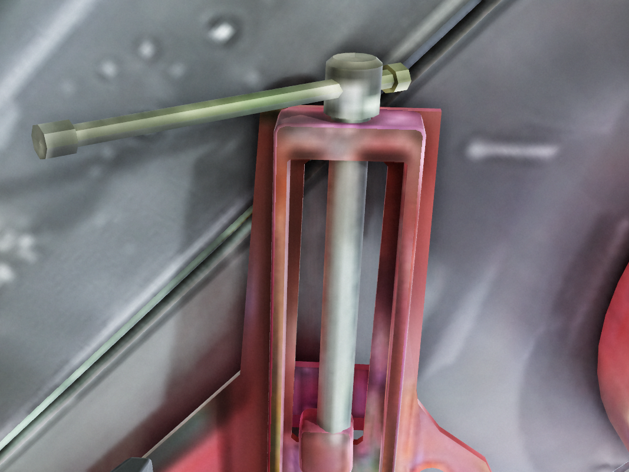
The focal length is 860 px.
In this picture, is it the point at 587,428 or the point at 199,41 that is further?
the point at 587,428

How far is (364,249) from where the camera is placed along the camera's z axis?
0.17 m

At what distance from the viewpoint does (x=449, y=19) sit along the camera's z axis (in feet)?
0.48

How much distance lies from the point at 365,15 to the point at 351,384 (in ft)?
0.22

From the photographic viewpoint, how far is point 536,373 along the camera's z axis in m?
0.20

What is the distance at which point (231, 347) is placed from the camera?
7.03 inches

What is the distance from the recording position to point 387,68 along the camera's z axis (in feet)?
0.47

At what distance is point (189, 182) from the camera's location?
15.7cm

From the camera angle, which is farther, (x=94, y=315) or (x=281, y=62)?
(x=94, y=315)

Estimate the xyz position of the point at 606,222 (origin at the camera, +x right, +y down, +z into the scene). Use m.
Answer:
(0.059, -0.003, 0.174)

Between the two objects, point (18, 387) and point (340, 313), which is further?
point (18, 387)

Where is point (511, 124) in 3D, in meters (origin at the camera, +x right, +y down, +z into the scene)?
(0.036, -0.020, 0.158)

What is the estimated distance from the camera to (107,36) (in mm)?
140

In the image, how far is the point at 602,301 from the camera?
18.6 centimetres

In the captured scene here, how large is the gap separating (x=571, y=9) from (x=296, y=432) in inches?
4.22

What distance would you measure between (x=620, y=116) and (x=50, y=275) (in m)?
0.11

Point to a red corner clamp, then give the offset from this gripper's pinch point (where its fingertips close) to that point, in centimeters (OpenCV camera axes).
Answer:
(407,145), offset (1.1, -5.0, 2.6)

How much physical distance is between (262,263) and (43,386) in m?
0.06
